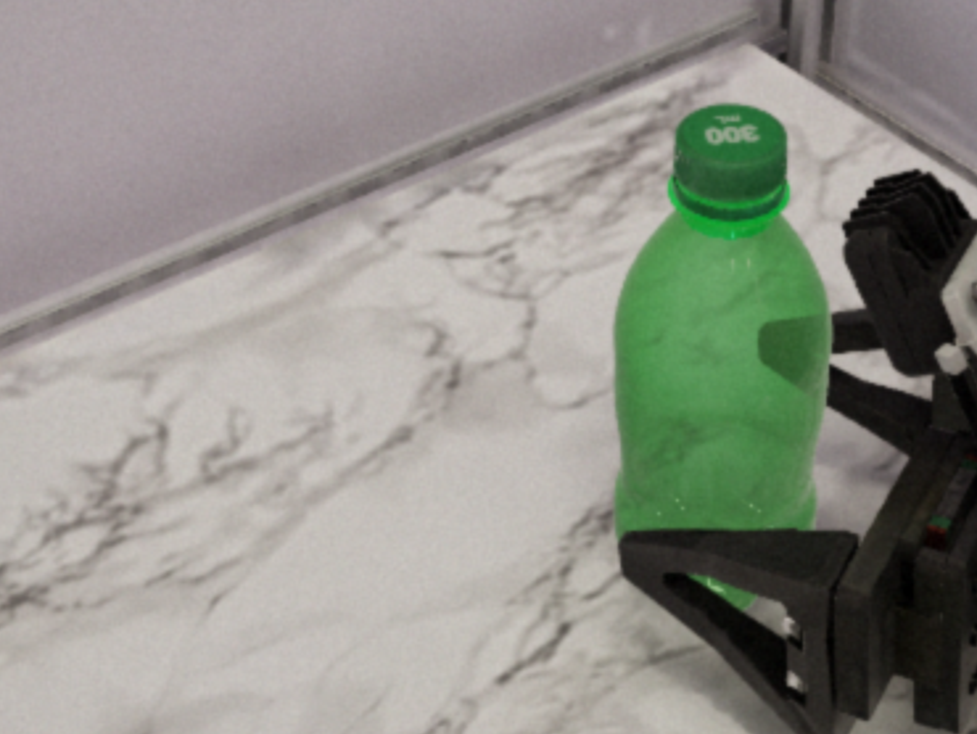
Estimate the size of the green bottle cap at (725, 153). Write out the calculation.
True size ≈ 3.0 cm
Edge pixels: (673, 153), (786, 153)
Size in pixels = 786 - 673 = 113 px
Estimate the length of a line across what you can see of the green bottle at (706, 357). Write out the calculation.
True size ≈ 6.0 cm
Edge pixels: (615, 357), (831, 357)
Size in pixels = 831 - 615 = 216 px
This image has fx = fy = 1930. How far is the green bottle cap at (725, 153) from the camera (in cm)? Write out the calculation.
Distance from the camera = focal length · true size / size in pixels = 1930 · 3.0 / 113 = 51.2 cm
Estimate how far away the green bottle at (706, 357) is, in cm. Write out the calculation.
Distance from the camera = focal length · true size / size in pixels = 1930 · 6.0 / 216 = 53.6 cm
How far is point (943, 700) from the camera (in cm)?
51.8
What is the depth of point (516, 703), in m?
0.561
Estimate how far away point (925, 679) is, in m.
0.517
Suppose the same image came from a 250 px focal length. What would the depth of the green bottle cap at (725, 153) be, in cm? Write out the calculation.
Distance from the camera = focal length · true size / size in pixels = 250 · 3.0 / 113 = 6.6 cm
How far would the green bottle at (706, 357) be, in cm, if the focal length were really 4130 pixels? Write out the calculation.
Distance from the camera = focal length · true size / size in pixels = 4130 · 6.0 / 216 = 114.7 cm
